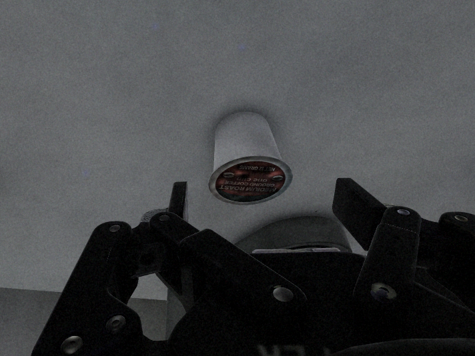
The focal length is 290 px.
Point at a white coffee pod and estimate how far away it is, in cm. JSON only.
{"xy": [245, 149], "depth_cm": 16.1}
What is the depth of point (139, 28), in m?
0.143
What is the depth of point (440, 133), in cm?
20.8
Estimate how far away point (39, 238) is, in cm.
32.0
